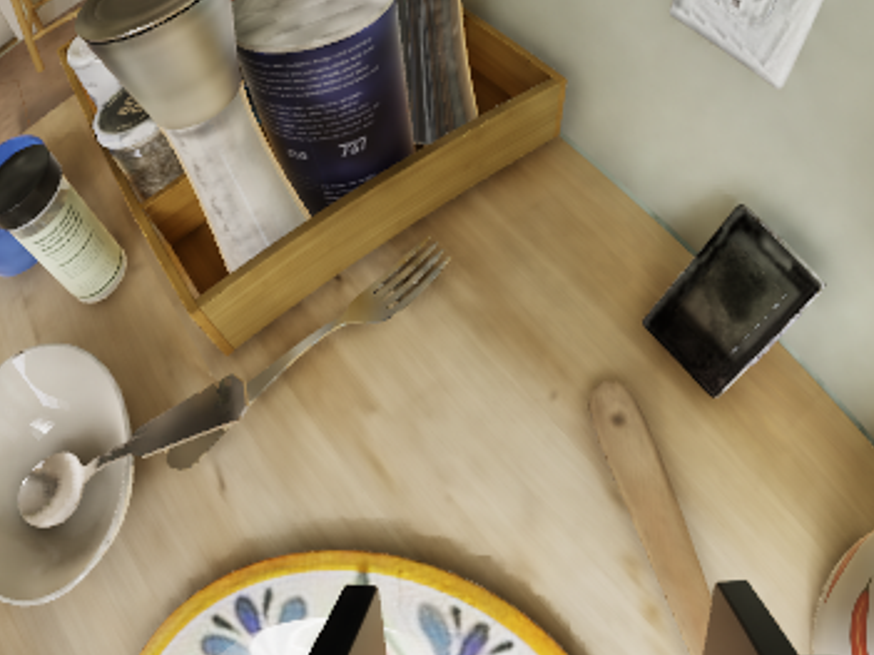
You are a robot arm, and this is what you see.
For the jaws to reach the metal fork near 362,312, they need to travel 0.095 m to the left, 0.048 m up and 0.227 m forward.
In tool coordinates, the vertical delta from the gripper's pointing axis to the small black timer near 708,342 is 0.034 m up.
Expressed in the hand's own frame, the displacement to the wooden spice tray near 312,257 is 0.121 m to the left, 0.080 m up and 0.216 m forward.
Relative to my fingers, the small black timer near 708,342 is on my right.
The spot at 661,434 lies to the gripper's right.
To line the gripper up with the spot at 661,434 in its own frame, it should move 0.071 m to the right and 0.017 m down.
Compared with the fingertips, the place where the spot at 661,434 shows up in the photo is higher.
